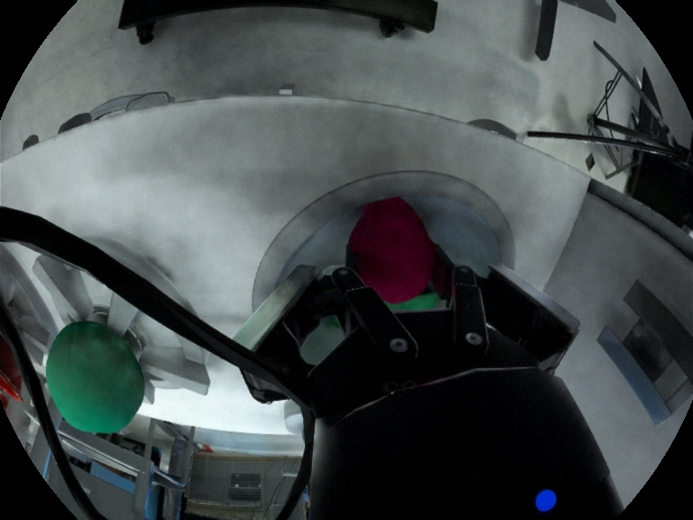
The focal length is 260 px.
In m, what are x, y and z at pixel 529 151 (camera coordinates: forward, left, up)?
(0.100, -0.094, 0.056)

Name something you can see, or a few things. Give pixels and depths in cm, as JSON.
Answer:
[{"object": "green ball", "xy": [107, 402], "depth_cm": 7.2}]

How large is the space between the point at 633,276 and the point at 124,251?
0.28 m

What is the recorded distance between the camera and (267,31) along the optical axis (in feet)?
1.11

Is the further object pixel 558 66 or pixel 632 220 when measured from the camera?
pixel 558 66

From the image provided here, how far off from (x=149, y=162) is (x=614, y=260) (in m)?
0.26

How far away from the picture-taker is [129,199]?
8.7cm

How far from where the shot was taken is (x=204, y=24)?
29.9 cm

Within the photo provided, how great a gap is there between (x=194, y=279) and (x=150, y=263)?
0.03 meters

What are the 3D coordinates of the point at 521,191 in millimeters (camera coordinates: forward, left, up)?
(113, -94, 37)

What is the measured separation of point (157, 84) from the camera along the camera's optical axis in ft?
1.13

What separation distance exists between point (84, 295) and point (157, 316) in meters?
0.13

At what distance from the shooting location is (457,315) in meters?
0.09

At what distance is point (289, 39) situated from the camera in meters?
0.35

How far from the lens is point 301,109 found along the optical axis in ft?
0.27

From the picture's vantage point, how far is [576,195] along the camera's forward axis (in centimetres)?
11.8

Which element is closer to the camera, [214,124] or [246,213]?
[214,124]
